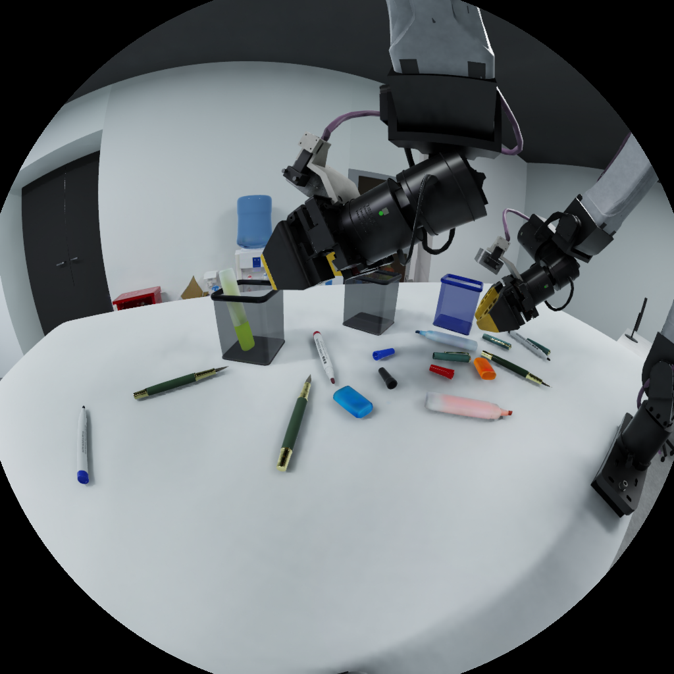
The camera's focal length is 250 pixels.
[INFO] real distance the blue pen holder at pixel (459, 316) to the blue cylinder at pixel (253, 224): 1.764 m
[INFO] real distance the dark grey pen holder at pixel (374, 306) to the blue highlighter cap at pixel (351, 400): 0.198 m
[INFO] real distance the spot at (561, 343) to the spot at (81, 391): 0.957 m
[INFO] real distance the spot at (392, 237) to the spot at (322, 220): 0.052 m
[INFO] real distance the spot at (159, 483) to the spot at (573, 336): 0.903 m
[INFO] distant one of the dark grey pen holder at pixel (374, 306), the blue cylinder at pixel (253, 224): the blue cylinder
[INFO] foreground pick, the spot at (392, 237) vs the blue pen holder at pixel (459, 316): the spot at (392, 237)
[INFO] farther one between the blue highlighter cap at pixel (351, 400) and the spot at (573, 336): the spot at (573, 336)
